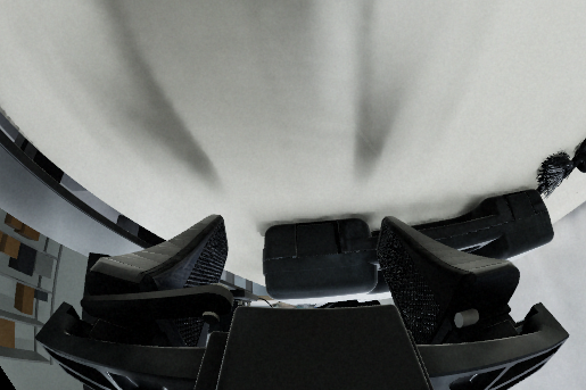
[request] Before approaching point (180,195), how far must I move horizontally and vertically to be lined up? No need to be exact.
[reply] 8 cm left / 1 cm up.
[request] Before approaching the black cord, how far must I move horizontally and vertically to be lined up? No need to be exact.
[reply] 23 cm right / 4 cm up.
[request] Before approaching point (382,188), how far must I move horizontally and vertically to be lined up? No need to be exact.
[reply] 5 cm right / 1 cm up.
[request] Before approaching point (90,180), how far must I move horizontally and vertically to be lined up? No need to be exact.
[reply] 14 cm left / 2 cm up.
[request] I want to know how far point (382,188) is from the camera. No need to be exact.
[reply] 16 cm.
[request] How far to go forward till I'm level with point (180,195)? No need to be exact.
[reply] 3 cm.
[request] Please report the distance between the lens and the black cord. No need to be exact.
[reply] 13 cm.
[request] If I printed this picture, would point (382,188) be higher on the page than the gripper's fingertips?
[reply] Yes.
